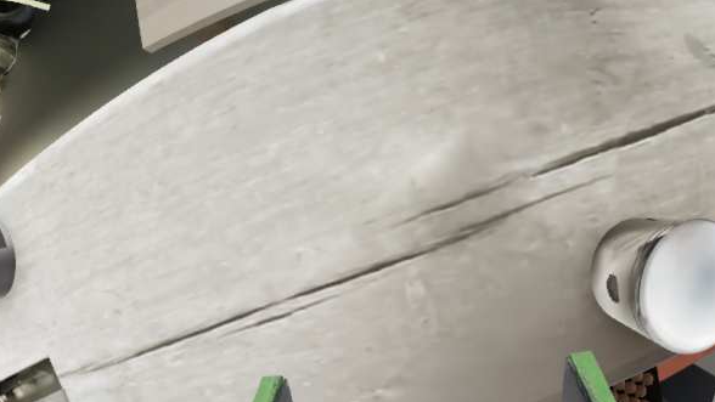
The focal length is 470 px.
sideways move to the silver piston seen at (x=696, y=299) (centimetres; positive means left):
-13.1
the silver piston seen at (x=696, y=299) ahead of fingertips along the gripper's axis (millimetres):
43
